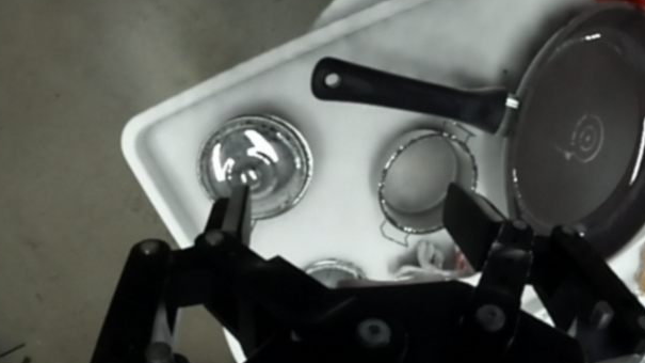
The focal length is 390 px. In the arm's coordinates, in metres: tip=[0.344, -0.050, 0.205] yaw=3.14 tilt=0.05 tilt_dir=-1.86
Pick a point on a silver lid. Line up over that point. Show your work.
Silver lid: pixel (231, 158)
Where the gripper would land: (308, 109)
Offset right in the picture: about -0.066 m
Offset up in the picture: about -0.033 m
Picture right, in the arm's axes = (cos(yaw), sin(yaw)) = (cos(3.14), sin(3.14)) = (-1.000, 0.002)
Picture up, in the arm's axes = (-sin(yaw), cos(yaw)) = (-0.002, -1.000)
Move = offset right * picture right + offset up * picture up = -0.066 * (-1.000, 0.002) + (-0.033) * (-0.002, -1.000) = (0.066, 0.033) m
Goal = tip + move = (0.344, -0.050) + (0.066, 0.033) = (0.410, -0.017) m
Distance to move = sqrt(0.066^2 + 0.033^2) = 0.074 m
Lined up before moving (within 0.02 m)? 0.074 >= 0.02, so no
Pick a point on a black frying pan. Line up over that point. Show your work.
Black frying pan: pixel (591, 77)
Where the gripper would land: (308, 109)
Offset right in the picture: about 0.328 m
Offset up in the picture: about 0.045 m
Picture right, in the arm's axes = (cos(yaw), sin(yaw)) = (cos(3.14), sin(3.14)) = (-1.000, 0.002)
Picture up, in the arm's axes = (-sin(yaw), cos(yaw)) = (-0.002, -1.000)
Move = offset right * picture right + offset up * picture up = 0.328 * (-1.000, 0.002) + 0.045 * (-0.002, -1.000) = (-0.328, -0.044) m
Goal = tip + move = (0.344, -0.050) + (-0.328, -0.044) = (0.016, -0.094) m
Distance to move = sqrt((-0.328)^2 + (-0.044)^2) = 0.331 m
Lined up before moving (within 0.02 m)? 0.331 >= 0.02, so no
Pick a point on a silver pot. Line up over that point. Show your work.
Silver pot: pixel (403, 200)
Where the gripper would land: (308, 109)
Offset right in the picture: about 0.098 m
Offset up in the picture: about -0.092 m
Picture right, in the arm's axes = (cos(yaw), sin(yaw)) = (cos(3.14), sin(3.14)) = (-1.000, 0.002)
Picture up, in the arm's axes = (-sin(yaw), cos(yaw)) = (-0.002, -1.000)
Move = offset right * picture right + offset up * picture up = 0.098 * (-1.000, 0.002) + (-0.092) * (-0.002, -1.000) = (-0.098, 0.092) m
Goal = tip + move = (0.344, -0.050) + (-0.098, 0.092) = (0.246, 0.042) m
Distance to move = sqrt((-0.098)^2 + 0.092^2) = 0.134 m
Lined up before moving (within 0.02 m)? 0.134 >= 0.02, so no
